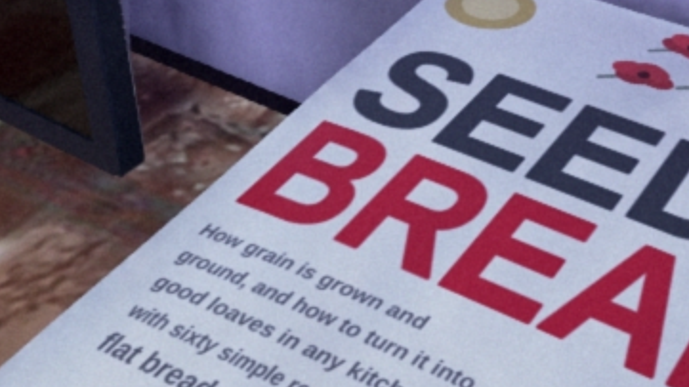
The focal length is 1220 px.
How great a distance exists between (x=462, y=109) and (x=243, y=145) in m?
0.147

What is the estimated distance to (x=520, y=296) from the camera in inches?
9.32

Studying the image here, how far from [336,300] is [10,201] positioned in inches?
7.67

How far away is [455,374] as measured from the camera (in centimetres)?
22.2

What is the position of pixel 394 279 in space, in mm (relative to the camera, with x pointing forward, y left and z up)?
(241, -10, -17)

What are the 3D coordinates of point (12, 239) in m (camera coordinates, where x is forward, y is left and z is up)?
(0.386, 0.103, -0.014)

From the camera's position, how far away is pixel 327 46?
0.423 meters

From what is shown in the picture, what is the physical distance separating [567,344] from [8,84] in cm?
19.3

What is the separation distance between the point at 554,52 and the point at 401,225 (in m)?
0.077

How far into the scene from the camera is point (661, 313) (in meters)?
0.232

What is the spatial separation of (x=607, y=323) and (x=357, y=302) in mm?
48

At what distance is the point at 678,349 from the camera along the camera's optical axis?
22.5 cm

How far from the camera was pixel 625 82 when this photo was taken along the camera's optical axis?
0.292 metres

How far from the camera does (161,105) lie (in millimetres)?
437

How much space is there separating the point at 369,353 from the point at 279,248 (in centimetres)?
3.4

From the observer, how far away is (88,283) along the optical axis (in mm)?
369

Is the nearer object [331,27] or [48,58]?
[48,58]

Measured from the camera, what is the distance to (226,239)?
0.253m

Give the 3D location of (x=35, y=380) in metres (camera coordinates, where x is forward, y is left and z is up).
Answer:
(0.226, 0.056, -0.034)
